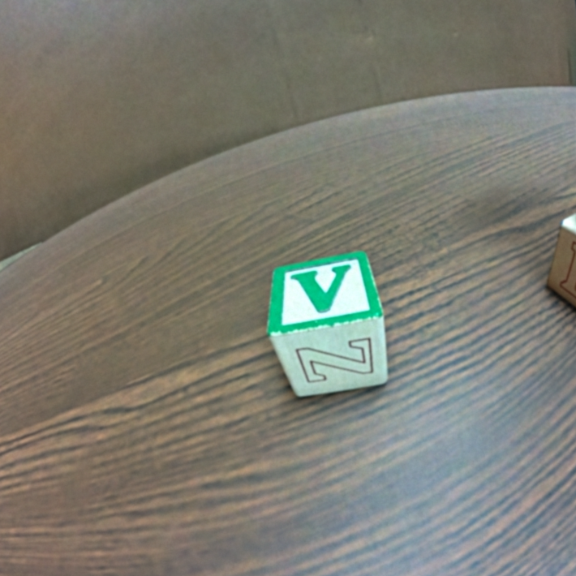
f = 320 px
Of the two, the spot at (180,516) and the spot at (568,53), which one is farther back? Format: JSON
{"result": "spot at (568,53)"}
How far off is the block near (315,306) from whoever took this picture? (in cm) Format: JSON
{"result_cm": 8.3}
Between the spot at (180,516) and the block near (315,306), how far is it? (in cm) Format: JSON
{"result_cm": 7.3}
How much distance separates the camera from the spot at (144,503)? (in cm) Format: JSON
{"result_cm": 7.9}
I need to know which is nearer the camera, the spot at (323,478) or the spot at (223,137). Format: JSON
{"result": "spot at (323,478)"}
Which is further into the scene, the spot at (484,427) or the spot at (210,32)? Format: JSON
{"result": "spot at (210,32)"}
